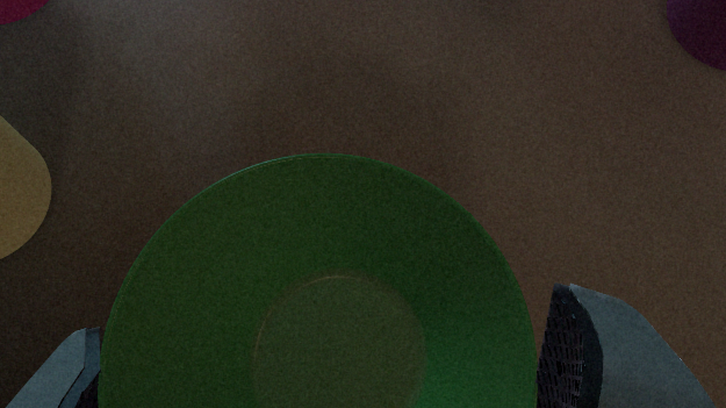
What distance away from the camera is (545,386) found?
0.097 m

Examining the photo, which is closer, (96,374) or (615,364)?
(615,364)

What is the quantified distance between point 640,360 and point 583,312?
11 millimetres

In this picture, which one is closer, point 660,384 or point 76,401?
point 660,384

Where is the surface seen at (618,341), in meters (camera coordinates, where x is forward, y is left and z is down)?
(0.080, -0.036, 0.019)

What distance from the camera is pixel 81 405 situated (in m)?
0.096

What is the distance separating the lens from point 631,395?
7.3cm

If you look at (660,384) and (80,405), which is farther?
(80,405)

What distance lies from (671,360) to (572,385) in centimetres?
1.4

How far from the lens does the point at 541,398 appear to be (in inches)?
3.87

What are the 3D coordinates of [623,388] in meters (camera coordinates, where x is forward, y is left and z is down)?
(0.074, -0.034, 0.024)

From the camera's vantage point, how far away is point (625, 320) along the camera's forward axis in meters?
0.084

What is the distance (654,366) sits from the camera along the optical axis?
0.076m

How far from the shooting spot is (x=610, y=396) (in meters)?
0.074

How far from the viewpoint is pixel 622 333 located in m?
0.081

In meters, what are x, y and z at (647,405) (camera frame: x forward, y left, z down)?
(0.072, -0.037, 0.026)

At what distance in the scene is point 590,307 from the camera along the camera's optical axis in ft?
0.282
